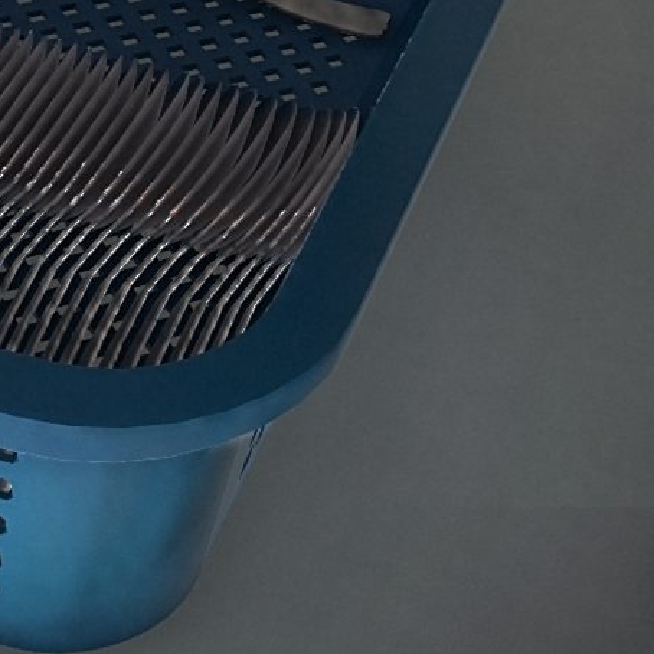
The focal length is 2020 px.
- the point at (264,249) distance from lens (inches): 22.1
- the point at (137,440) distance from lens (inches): 14.2
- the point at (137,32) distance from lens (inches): 25.4
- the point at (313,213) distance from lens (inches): 21.0
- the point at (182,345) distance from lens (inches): 19.9
